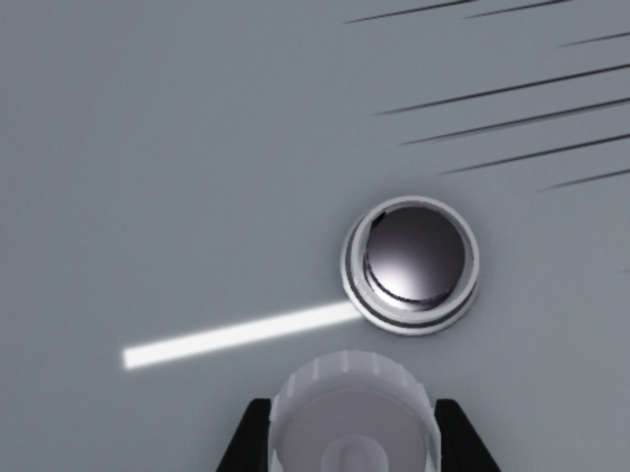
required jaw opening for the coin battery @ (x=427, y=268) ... 2.0 cm
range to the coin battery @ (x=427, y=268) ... 12.1 cm
